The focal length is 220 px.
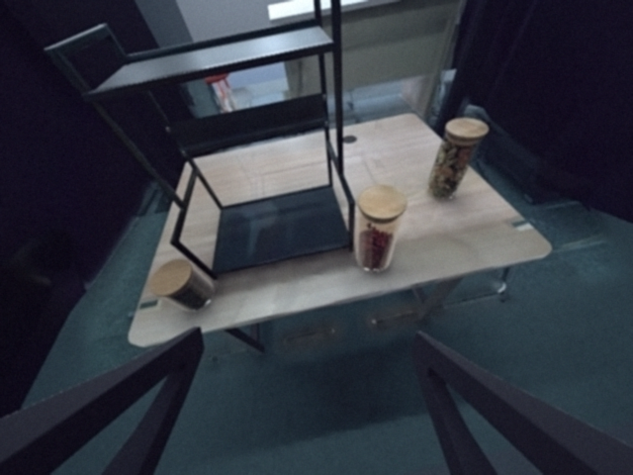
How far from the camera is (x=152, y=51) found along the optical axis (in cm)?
31.7

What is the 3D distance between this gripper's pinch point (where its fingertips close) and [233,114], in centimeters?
42.2

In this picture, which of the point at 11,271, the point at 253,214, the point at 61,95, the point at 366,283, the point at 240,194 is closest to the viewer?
the point at 366,283

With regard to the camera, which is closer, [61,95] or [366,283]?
[366,283]

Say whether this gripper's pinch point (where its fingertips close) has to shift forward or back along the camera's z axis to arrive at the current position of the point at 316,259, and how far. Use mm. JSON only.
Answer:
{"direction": "forward", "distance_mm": 347}

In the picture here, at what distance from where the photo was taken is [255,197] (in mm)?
593

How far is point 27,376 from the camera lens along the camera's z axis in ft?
2.985

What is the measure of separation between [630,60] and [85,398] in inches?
63.76

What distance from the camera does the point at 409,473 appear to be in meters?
0.649

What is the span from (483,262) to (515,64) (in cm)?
155.7

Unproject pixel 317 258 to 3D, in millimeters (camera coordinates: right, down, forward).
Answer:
(3, 44, 452)

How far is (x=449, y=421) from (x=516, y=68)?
1.892 m

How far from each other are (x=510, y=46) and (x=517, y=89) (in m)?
0.250

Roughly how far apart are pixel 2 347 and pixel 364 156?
1.537 m

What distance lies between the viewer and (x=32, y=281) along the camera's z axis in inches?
38.45

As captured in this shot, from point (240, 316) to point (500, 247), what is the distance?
50.3cm

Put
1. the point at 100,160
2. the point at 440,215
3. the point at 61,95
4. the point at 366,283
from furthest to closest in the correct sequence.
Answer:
the point at 100,160
the point at 61,95
the point at 440,215
the point at 366,283

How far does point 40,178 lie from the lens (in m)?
1.015

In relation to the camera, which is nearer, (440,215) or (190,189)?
(190,189)

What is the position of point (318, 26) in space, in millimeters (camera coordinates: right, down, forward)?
(4, -311, 323)

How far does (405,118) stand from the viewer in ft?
2.448

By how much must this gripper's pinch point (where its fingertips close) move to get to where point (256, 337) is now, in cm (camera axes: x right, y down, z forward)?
(-22.8, 34.0, 74.5)

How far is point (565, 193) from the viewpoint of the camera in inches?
42.73

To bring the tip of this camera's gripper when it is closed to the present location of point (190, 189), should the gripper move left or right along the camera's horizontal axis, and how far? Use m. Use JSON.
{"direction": "left", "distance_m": 0.238}

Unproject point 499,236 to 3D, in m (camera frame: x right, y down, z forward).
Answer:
(0.361, -0.003, 0.433)

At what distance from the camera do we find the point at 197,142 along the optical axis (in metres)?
0.424
